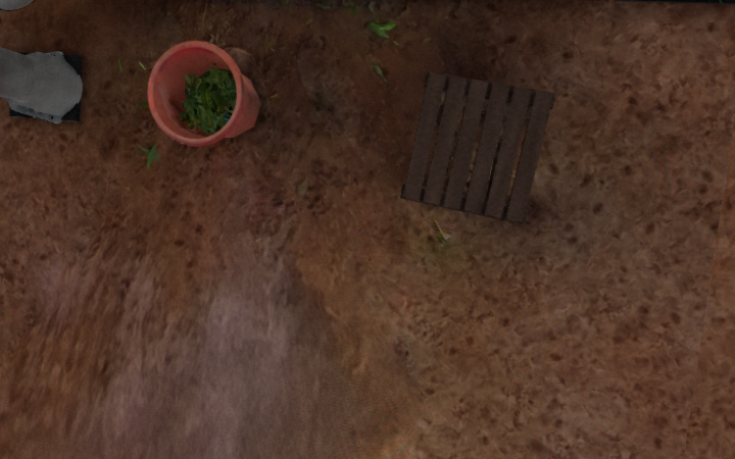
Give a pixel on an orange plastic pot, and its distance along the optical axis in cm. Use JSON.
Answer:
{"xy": [161, 89], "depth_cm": 112.4}

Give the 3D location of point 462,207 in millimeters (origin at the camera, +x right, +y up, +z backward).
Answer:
(190, 45, -1001)

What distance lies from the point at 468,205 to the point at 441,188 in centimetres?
6.2

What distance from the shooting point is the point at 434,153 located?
99.6 cm

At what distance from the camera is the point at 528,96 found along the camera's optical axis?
956 millimetres

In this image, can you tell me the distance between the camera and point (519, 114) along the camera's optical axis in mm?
962

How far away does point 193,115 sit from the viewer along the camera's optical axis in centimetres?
116.3

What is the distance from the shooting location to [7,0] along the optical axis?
0.821 meters

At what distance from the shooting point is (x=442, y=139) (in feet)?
3.251

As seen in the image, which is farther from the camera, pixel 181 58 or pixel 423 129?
pixel 181 58

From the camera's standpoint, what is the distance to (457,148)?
987 millimetres

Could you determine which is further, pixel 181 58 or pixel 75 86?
pixel 75 86

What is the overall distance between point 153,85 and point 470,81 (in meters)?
0.679

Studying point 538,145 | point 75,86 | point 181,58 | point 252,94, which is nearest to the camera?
point 538,145

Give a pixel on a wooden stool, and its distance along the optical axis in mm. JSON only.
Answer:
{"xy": [466, 93], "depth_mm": 983}

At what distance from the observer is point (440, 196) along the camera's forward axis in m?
1.000

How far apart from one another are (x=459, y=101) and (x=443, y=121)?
49 millimetres

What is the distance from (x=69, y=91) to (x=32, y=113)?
0.484 feet

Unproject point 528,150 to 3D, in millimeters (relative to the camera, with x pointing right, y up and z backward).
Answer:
(309, 153, -964)
